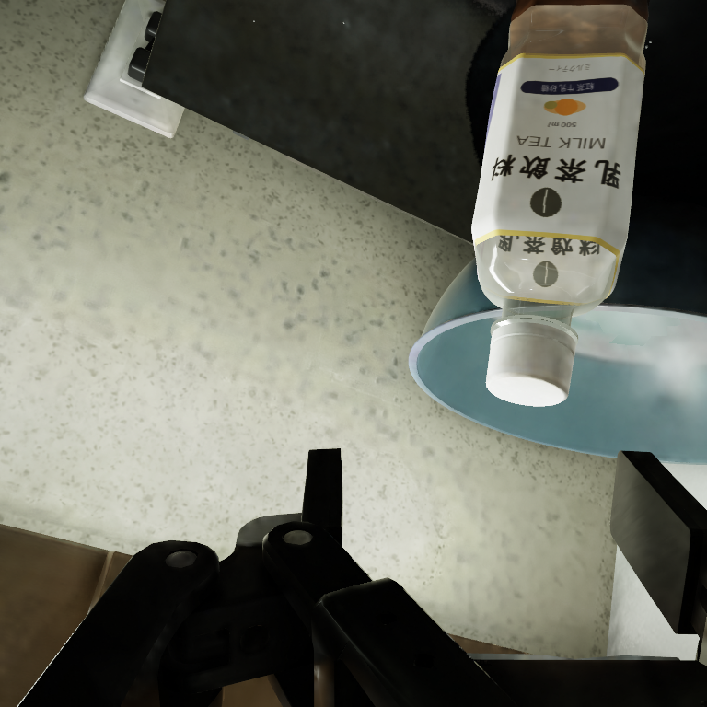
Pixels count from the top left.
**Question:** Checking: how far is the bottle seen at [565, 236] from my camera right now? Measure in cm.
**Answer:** Roughly 26.4 cm from the viewpoint.

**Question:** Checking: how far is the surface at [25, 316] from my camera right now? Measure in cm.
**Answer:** Roughly 50.1 cm from the viewpoint.

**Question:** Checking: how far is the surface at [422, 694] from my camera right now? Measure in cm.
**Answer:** Roughly 8.0 cm from the viewpoint.

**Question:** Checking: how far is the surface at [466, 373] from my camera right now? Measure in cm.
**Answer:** Roughly 60.9 cm from the viewpoint.

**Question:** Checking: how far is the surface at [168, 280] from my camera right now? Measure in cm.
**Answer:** Roughly 54.9 cm from the viewpoint.

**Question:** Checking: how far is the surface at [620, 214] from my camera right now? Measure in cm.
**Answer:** Roughly 26.7 cm from the viewpoint.

